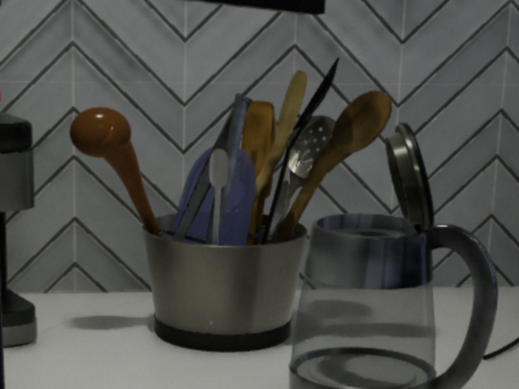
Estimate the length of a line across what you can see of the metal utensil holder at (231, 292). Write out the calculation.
Real size ~ 18.0 cm
Edge pixels: (150, 280), (296, 287)
Size in the image = sqrt((296 - 150)**2 + (287 - 280)**2) = 146 px
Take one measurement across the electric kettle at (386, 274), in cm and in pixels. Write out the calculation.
Real size ~ 19.6 cm
Edge pixels: (305, 261), (498, 292)
Size in the image = sqrt((498 - 305)**2 + (292 - 261)**2) = 195 px
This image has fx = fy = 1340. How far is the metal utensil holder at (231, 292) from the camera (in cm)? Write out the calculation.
Depth = focal length * real size / size in the image = 1340 * 18.0 / 146 = 165.2 cm
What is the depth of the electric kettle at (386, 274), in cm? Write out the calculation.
Depth = focal length * real size / size in the image = 1340 * 19.6 / 195 = 134.7 cm
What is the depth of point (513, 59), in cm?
186.0
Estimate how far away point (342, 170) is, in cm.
187.5
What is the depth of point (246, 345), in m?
1.627
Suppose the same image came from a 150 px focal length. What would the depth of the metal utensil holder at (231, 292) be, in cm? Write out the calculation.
Depth = focal length * real size / size in the image = 150 * 18.0 / 146 = 18.5 cm
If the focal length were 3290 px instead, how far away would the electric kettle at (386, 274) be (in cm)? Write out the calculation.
Depth = focal length * real size / size in the image = 3290 * 19.6 / 195 = 330.7 cm
